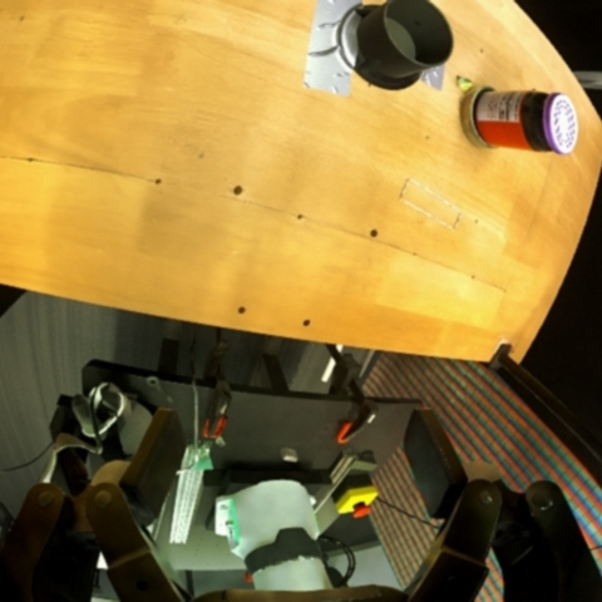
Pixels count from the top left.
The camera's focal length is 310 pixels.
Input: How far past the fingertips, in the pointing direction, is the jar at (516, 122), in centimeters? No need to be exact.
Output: around 19 centimeters
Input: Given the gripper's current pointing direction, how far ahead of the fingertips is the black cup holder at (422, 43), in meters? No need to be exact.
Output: around 0.23 meters
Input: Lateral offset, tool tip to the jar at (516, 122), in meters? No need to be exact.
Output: right: 0.23 meters
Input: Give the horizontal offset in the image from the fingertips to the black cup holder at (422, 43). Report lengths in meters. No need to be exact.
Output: right: 0.14 meters
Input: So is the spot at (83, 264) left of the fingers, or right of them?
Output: left
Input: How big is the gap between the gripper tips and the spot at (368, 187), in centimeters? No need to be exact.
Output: around 27 centimeters
